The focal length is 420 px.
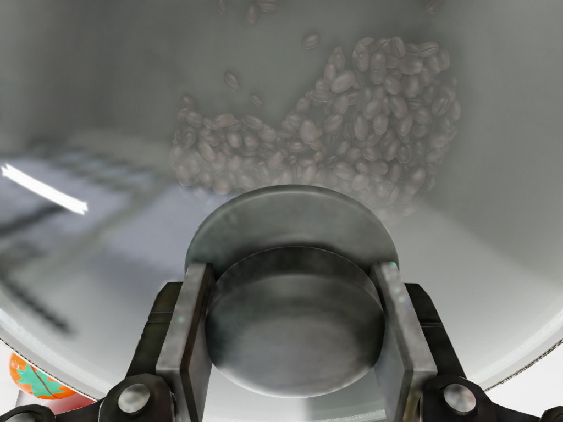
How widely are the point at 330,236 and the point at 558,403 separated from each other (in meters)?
0.398

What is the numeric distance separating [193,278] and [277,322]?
2.7 cm

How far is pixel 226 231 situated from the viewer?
0.343 feet

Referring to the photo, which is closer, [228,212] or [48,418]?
[48,418]

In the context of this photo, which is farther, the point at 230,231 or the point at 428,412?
the point at 230,231

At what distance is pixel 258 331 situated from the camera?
0.295 feet

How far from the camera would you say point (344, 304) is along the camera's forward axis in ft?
0.291

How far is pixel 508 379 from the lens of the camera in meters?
0.177

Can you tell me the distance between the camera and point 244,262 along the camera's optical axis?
0.310 ft

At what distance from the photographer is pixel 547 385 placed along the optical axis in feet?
1.190

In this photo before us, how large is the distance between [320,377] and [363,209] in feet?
0.138

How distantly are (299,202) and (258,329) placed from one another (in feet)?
0.103

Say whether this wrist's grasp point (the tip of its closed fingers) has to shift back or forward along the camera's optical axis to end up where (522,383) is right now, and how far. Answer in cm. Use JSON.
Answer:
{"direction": "forward", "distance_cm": 24.2}

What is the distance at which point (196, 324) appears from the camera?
0.091 metres

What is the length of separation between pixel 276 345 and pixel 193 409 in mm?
22

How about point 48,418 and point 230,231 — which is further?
point 230,231

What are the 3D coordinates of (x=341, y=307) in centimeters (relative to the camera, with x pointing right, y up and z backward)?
(1.3, -2.1, -8.9)

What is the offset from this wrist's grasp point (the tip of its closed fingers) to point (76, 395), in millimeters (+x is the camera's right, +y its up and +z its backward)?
(-166, -126, -211)

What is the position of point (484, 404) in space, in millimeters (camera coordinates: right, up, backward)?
(36, -34, -73)

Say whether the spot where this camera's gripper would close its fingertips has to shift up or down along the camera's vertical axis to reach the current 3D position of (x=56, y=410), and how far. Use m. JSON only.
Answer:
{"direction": "down", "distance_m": 0.131}

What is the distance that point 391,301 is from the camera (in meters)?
0.096

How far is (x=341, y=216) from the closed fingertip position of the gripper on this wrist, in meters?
0.028

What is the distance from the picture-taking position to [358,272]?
95mm

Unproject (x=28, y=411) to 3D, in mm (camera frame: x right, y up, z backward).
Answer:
(-44, -35, -72)
